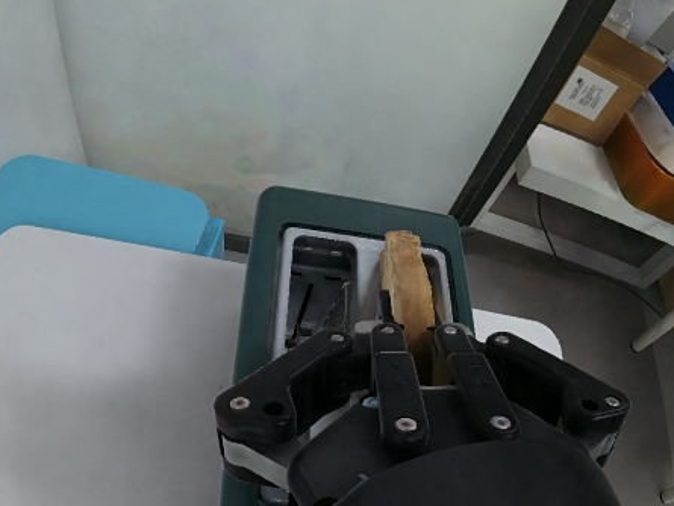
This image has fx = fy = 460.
less depth (the point at (527,279) vs the point at (574,226)) ... the point at (527,279)
less depth (the point at (542,279) vs the point at (117,385)) ... the point at (117,385)
less depth (the point at (111,426) vs the point at (617,347)) ... the point at (111,426)
camera-to-point at (571,49) distance ... 57.5 centimeters
